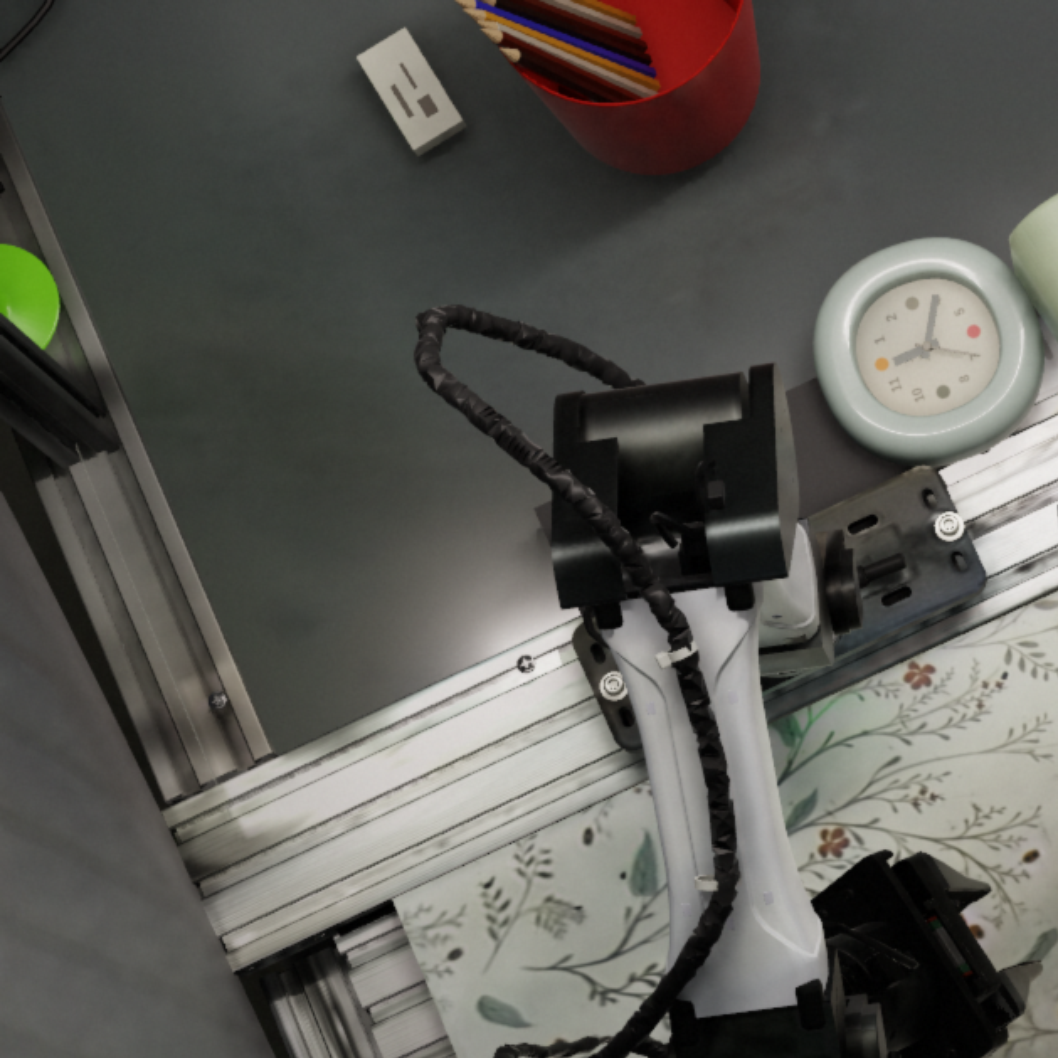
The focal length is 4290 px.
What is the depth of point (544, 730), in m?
2.136
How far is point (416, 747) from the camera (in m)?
2.136
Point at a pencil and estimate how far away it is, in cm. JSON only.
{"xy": [535, 19], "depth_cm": 208.2}
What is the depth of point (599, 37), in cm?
214.1
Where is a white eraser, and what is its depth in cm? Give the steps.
Location: (416, 98)
Opposite edges: (380, 42), (442, 142)
Size in pixels = sqrt((442 - 380)^2 + (142 - 42)^2) = 118 px
Actual size: about 6.2 cm
Depth = focal length * actual size / size in pixels = 4290 * 6.2 / 118 = 225.4 cm
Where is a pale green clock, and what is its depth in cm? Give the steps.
Location: (947, 322)
Opposite edges: (820, 388), (1037, 316)
Size in pixels = sqrt((1037 - 820)^2 + (388 - 316)^2) = 229 px
Actual size: about 11.3 cm
Depth = focal length * actual size / size in pixels = 4290 * 11.3 / 229 = 211.7 cm
